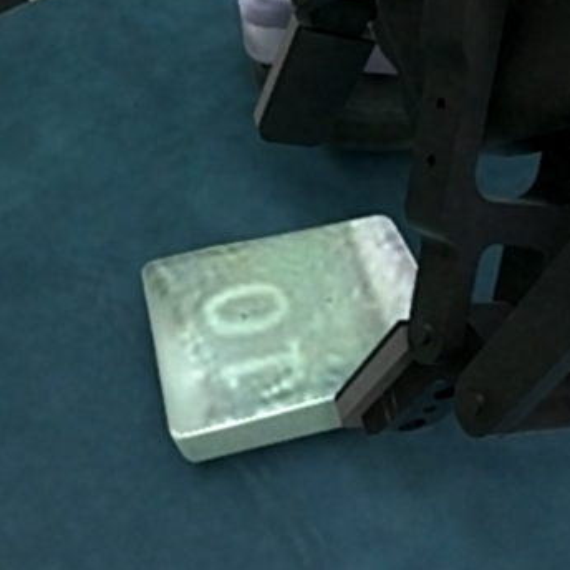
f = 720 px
Give me the range from the camera to the spot at (444, 492). Round it.
=> Approximately 7in.
Can you tell how far the spot at (471, 527) is from the camera? Round it.
=> Approximately 7in.
What is the Euclidean distance between the spot at (216, 88) and the spot at (322, 464)? Round it.
=> Approximately 6in.
The spot at (393, 90) is how far from the camera? Round it.
=> Approximately 10in.
